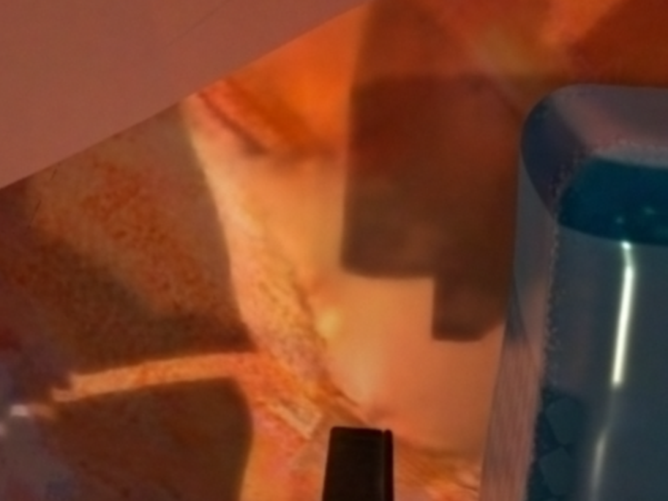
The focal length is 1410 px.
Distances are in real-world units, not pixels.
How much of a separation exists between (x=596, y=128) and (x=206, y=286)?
7.5 cm

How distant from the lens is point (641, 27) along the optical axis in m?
0.198

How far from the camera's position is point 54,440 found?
0.219m

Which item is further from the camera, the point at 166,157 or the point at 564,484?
the point at 166,157

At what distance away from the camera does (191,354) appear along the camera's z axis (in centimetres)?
21.5

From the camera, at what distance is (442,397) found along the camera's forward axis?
0.216 m

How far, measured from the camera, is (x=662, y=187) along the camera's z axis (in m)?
0.143

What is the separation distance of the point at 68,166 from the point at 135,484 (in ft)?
0.177

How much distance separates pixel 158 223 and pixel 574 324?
0.079 meters

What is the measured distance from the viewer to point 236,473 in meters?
0.221

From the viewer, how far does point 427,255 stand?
20.9cm

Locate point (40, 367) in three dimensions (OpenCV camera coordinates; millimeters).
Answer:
(-44, 18, 213)

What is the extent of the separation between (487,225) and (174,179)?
4.6 centimetres

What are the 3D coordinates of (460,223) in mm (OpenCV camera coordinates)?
(19, -4, 208)

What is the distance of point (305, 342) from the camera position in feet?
0.703

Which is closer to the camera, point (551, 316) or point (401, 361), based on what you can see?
point (551, 316)

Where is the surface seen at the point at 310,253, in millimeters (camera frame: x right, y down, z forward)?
(-4, 0, 210)

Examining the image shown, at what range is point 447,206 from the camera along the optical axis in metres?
0.207

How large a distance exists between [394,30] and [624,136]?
56mm

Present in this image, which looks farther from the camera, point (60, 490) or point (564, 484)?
point (60, 490)
